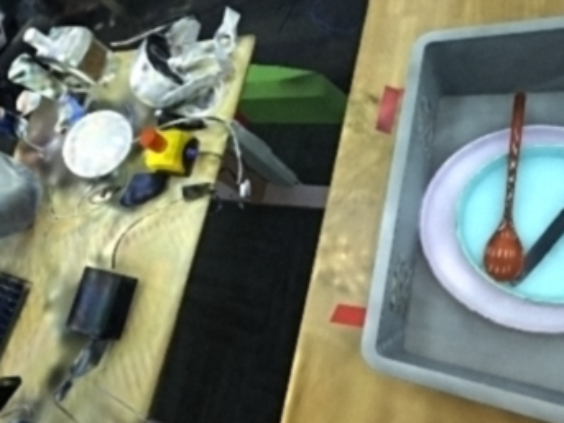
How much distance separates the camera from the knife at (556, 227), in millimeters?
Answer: ~442 millimeters
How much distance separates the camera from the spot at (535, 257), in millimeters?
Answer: ~449 millimeters
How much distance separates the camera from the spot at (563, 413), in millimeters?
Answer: ~322 millimeters
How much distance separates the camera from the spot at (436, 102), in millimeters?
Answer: ~555 millimeters
